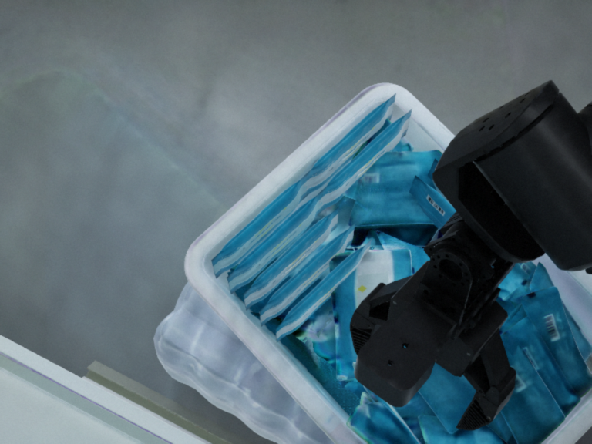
What's the z-distance of the wipe packet at (x=543, y=309) from the camera? Tell me briefly.
Somewhere near 4.5 feet.
distance from camera to pixel (x=377, y=401)? Tell me briefly.
4.4 feet from the camera.
Need depth of pixel (x=346, y=424) from the camera. Tell me briefly.
4.3 feet.
what is distance of pixel (x=297, y=215) to the camera
Tell me briefly.
Close to 4.5 feet.
How far is pixel (x=405, y=196) from where the picture was taken? Tell me briefly.
Depth: 4.7 feet.
Depth reading at pixel (x=539, y=280)? Tell me briefly.
4.6 feet, roughly.
Could you estimate how far pixel (x=248, y=363) is from the camera? Answer in a sentence.
It's about 5.0 feet away.
How far off is pixel (x=356, y=100) from whoever took this picture? Tell me briefly.
4.7 feet or so.
